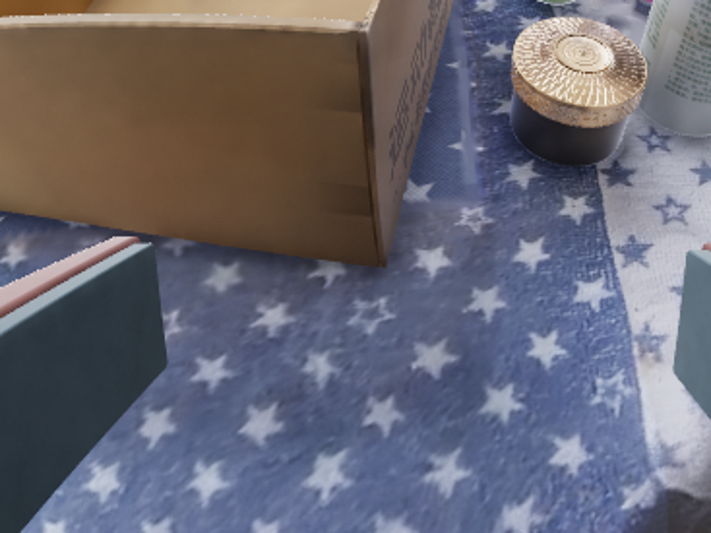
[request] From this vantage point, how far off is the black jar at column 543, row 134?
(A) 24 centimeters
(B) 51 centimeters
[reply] (A) 24 centimeters
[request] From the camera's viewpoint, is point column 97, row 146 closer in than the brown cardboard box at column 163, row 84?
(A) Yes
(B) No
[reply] (B) No
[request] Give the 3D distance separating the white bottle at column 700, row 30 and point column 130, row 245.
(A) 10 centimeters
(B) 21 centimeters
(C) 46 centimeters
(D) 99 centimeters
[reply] (B) 21 centimeters
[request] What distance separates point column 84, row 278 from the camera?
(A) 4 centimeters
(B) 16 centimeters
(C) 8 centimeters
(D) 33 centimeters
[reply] (C) 8 centimeters
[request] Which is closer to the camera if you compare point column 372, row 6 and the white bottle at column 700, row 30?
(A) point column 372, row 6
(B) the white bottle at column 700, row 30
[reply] (A) point column 372, row 6
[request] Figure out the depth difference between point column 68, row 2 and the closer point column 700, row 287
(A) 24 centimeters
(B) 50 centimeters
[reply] (A) 24 centimeters
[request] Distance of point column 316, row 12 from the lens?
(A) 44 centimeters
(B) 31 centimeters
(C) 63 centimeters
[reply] (B) 31 centimeters
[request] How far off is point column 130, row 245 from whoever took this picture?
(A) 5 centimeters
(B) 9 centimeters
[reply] (B) 9 centimeters
